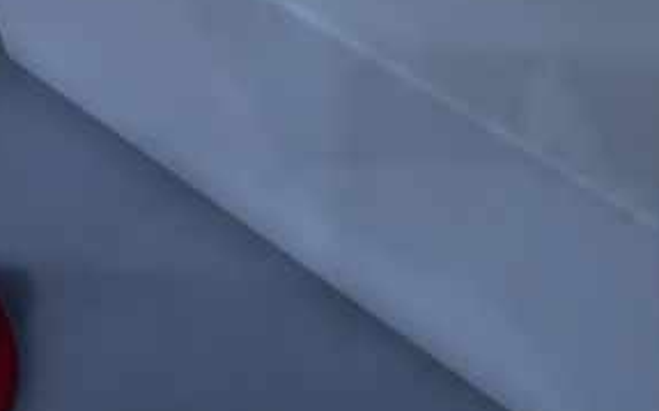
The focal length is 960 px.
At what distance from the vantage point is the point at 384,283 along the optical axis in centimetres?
14.0

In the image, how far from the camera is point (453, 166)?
0.354ft

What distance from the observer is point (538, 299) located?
4.55 inches

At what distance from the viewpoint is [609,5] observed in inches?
4.27

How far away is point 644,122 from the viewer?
0.326 feet

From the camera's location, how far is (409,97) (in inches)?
4.11

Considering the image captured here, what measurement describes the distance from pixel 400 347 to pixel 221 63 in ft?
0.170

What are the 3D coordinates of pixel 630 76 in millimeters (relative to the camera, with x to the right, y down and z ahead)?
(32, -14, 103)

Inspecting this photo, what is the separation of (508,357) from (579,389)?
1.1 cm

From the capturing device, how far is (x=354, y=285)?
147mm

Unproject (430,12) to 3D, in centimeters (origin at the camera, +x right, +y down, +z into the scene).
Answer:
(1.1, -2.2, 10.7)

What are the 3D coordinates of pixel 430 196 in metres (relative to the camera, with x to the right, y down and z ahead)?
(0.012, -0.001, 0.115)

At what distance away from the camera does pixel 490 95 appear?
101 millimetres

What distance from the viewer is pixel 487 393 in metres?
0.143
